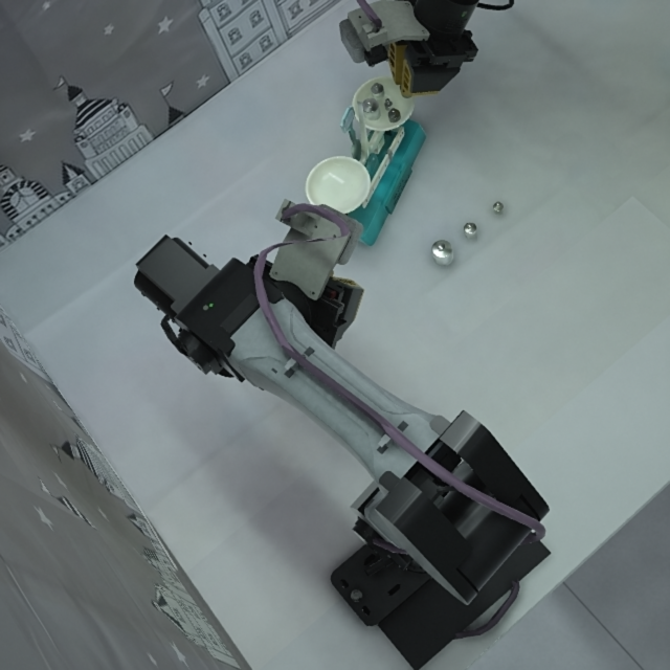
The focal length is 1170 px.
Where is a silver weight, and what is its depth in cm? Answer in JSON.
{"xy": [438, 251], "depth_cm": 129.1}
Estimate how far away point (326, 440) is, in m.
1.258
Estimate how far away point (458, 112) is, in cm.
137.8
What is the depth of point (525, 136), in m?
1.352
